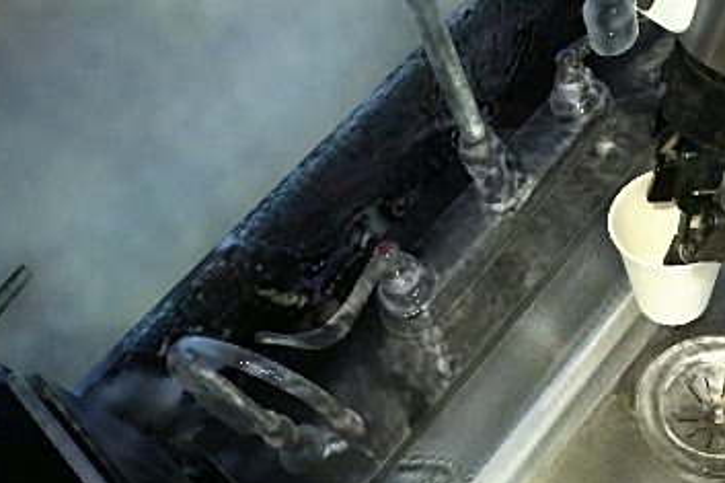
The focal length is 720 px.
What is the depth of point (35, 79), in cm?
36.5
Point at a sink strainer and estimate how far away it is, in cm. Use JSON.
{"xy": [713, 393], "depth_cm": 60.9}
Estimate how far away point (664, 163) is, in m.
0.50
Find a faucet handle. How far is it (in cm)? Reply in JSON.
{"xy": [391, 251], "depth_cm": 47.6}
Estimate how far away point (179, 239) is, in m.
0.47
